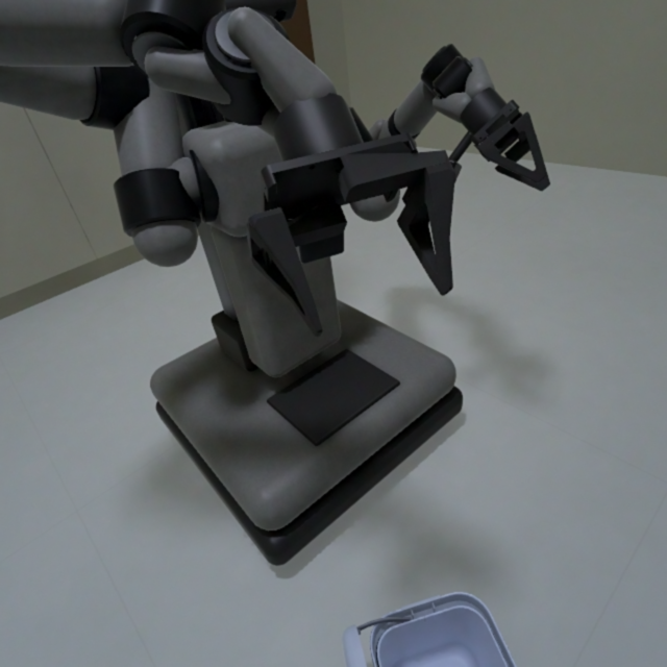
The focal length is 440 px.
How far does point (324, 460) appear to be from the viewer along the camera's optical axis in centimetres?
70.6

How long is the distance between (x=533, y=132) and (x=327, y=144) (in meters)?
0.380

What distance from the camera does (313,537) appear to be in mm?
732

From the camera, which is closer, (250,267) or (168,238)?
(168,238)

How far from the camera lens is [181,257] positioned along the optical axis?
56.7cm

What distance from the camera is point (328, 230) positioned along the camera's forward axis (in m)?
0.321

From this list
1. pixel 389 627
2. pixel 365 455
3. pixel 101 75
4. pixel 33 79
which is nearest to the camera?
pixel 33 79

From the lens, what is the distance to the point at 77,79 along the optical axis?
48.5cm

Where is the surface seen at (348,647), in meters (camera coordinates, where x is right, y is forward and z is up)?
(0.017, 0.504, -0.356)

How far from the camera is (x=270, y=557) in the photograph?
693 millimetres

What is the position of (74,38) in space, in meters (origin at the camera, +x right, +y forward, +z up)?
(-0.177, 0.304, 0.202)

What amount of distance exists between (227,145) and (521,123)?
35.7 centimetres

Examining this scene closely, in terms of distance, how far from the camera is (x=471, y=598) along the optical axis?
552mm

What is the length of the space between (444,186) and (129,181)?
40.6 centimetres

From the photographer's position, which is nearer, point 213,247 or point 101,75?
point 101,75

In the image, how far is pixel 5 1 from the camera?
0.293m

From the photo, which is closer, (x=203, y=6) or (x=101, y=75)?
(x=203, y=6)

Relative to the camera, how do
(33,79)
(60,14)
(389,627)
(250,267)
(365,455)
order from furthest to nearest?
(365,455)
(250,267)
(389,627)
(33,79)
(60,14)

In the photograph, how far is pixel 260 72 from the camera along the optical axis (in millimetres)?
288

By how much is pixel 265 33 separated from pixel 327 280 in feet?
1.626

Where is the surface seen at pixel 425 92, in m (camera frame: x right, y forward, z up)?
(0.150, 0.724, 0.393)

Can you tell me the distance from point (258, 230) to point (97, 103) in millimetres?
396

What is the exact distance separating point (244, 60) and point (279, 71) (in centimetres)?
2.5
